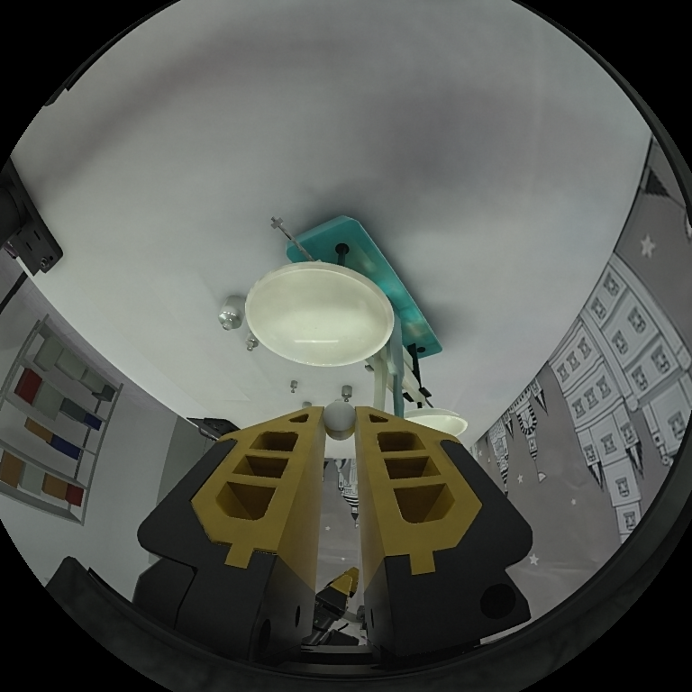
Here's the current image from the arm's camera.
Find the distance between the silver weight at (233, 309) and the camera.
8.4 inches

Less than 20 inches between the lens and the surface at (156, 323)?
yes

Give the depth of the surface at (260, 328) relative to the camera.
5.2 inches

